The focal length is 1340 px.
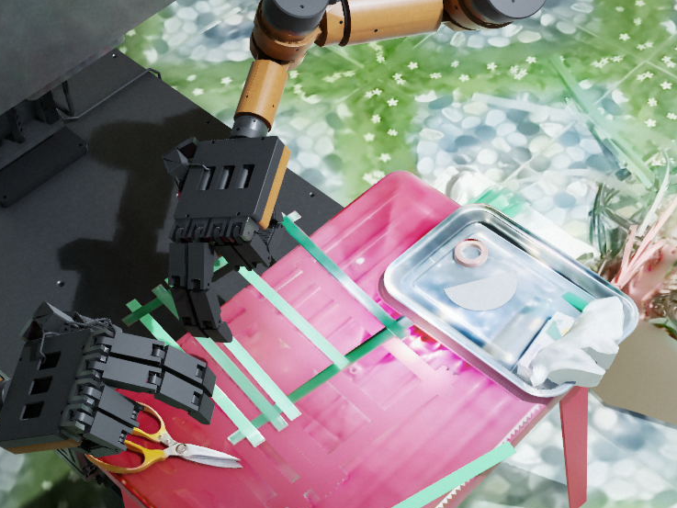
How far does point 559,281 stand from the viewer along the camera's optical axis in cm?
179.8

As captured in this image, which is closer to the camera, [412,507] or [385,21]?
[412,507]

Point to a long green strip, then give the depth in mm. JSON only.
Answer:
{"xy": [442, 484], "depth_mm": 1611}

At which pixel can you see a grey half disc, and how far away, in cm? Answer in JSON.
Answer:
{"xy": [492, 298], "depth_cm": 178.3}

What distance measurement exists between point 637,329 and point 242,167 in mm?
869

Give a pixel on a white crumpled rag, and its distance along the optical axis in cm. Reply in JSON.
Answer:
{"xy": [606, 319], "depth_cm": 170.4}

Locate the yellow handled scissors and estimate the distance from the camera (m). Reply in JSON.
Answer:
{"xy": [209, 455], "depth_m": 1.653}

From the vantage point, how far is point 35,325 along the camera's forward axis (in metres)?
1.52

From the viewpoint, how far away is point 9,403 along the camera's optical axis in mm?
1483

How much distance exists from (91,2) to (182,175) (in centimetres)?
24.5

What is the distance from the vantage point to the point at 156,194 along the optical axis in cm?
206.3

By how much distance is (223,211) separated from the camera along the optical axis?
1.65m

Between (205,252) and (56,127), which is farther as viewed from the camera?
(56,127)

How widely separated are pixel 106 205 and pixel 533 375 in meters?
0.75

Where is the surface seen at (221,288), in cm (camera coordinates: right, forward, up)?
(-16.8, 193.5, -5.0)

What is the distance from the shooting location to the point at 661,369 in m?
2.21

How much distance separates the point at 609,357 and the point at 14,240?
90.8 centimetres

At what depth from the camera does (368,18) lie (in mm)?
1736

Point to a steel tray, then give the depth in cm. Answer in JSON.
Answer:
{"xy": [507, 341], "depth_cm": 173.9}

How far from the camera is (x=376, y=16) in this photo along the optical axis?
5.703 feet

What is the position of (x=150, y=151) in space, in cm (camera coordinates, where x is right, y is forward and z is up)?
(-29.8, 212.4, 16.3)
